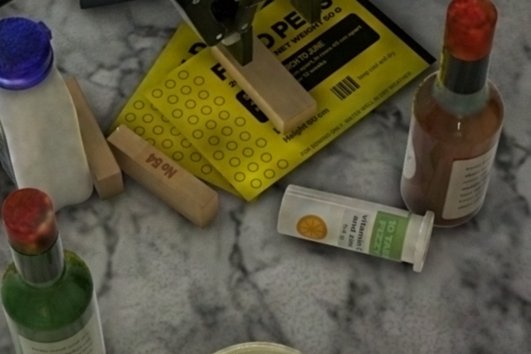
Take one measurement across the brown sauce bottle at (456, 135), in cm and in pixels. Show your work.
Real span ≈ 4.9 cm
Edge pixels: (409, 128), (497, 142)
Span in pixels = √((497 − 409)² + (142 − 128)²) = 89 px
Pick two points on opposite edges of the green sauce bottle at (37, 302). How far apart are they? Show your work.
Real span ≈ 4.8 cm
Edge pixels: (3, 309), (95, 292)
Span in pixels = √((95 − 3)² + (309 − 292)²) = 94 px
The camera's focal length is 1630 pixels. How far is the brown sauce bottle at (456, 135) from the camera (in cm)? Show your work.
Depth = focal length × real span ÷ span in pixels = 1630 × 4.9 ÷ 89 = 89.7 cm
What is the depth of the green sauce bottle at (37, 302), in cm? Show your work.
Depth = focal length × real span ÷ span in pixels = 1630 × 4.8 ÷ 94 = 83.2 cm
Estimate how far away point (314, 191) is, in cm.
94.6
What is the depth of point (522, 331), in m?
0.922
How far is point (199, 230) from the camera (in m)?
0.968
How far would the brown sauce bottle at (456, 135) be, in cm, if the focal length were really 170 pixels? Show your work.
Depth = focal length × real span ÷ span in pixels = 170 × 4.9 ÷ 89 = 9.4 cm
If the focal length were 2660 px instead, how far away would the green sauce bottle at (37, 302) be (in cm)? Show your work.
Depth = focal length × real span ÷ span in pixels = 2660 × 4.8 ÷ 94 = 135.8 cm
